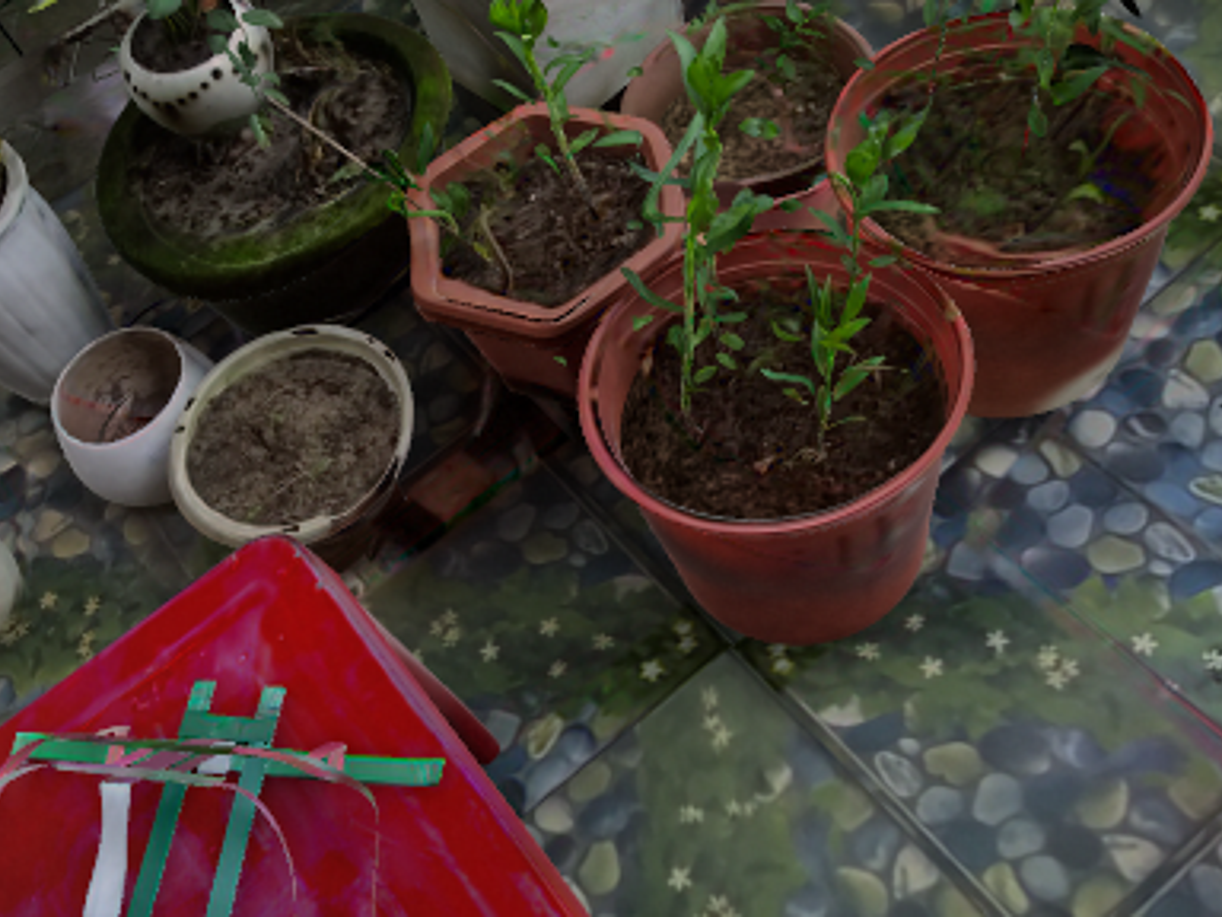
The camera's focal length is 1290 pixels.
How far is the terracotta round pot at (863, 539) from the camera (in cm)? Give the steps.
True size ≈ 33.0 cm
Opposite edges: (626, 298), (973, 385)
Size in the image = √((973 − 626)² + (385 − 298)²) = 358 px
Distance = focal length × true size ÷ size in the image = 1290 × 33.0 ÷ 358 = 118.9 cm
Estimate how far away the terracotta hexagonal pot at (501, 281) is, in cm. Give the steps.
True size ≈ 26.0 cm
Opposite edges: (410, 261), (623, 114)
Size in the image = √((623 − 410)² + (261 − 114)²) = 259 px
Distance = focal length × true size ÷ size in the image = 1290 × 26.0 ÷ 259 = 129.5 cm
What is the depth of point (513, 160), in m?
1.35
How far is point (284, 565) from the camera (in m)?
0.86
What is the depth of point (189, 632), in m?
0.85
